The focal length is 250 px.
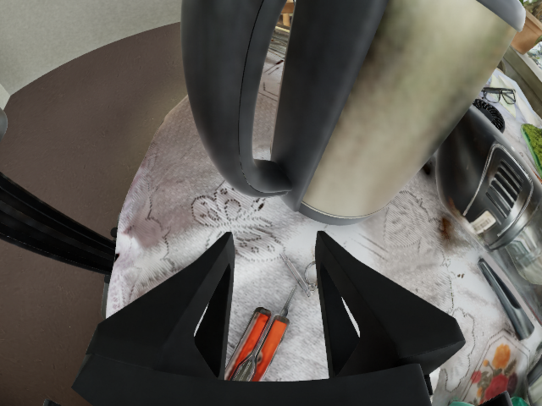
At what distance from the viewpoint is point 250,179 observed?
0.449 ft

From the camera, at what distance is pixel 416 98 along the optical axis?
92 mm

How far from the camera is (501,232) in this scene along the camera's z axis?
16.8 centimetres

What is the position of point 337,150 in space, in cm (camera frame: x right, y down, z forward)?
(4.0, -3.1, 14.4)

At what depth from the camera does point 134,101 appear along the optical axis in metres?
1.377

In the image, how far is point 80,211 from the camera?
107.4 centimetres

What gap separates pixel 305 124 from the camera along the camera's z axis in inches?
5.35

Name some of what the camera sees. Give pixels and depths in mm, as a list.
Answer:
- long dark appliance (483, 167): 172 mm
- silver kettle (341, 87): 101 mm
- black eyeglasses (494, 96): 350 mm
- dark tapered rod (519, 322): 174 mm

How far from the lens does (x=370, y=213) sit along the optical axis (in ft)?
0.708

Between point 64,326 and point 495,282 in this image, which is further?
point 64,326

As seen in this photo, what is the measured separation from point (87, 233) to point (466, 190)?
2.275ft

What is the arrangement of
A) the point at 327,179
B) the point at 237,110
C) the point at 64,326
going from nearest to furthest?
the point at 237,110 → the point at 327,179 → the point at 64,326

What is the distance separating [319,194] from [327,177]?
25 mm

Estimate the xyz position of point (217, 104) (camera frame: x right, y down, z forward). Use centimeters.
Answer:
(-1.8, -3.3, 7.7)

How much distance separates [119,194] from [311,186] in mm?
1236

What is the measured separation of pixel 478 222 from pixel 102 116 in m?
1.849

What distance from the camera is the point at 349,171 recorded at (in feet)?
0.506

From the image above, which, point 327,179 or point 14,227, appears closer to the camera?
point 327,179
